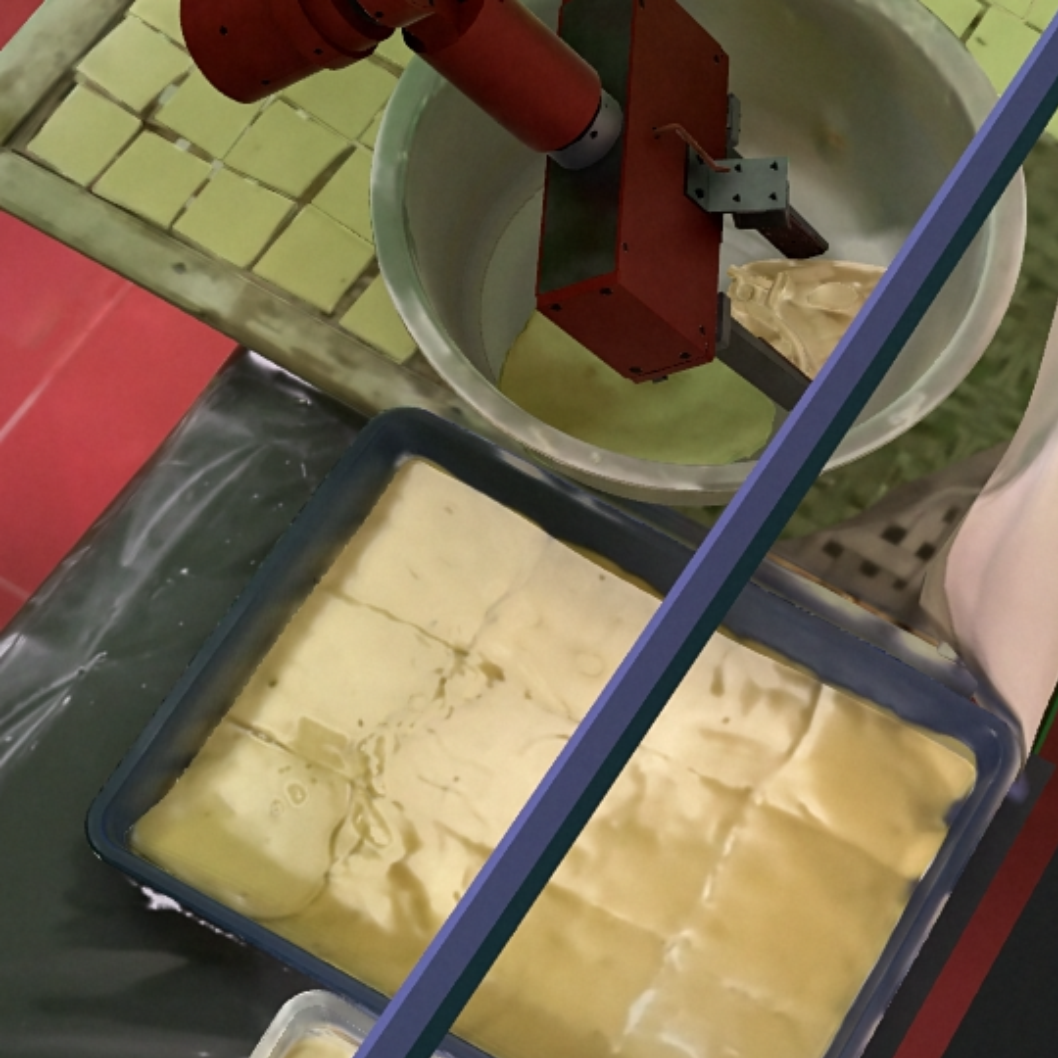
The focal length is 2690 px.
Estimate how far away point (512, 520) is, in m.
1.25
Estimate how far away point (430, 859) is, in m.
1.18
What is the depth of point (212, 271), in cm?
130.0
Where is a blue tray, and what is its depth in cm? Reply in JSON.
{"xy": [406, 443], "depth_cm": 125.8}
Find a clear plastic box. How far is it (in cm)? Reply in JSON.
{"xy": [285, 1023], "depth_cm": 112.8}
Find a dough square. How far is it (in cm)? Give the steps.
Location: (155, 187)
Edge pixels: (117, 159), (189, 199)
Size in pixels = sqrt((189 - 117)^2 + (199 - 159)^2) = 82 px
Physical size ≈ 4.3 cm
Depth = focal length * physical size / size in pixels = 2690 * 4.3 / 82 = 141.1 cm
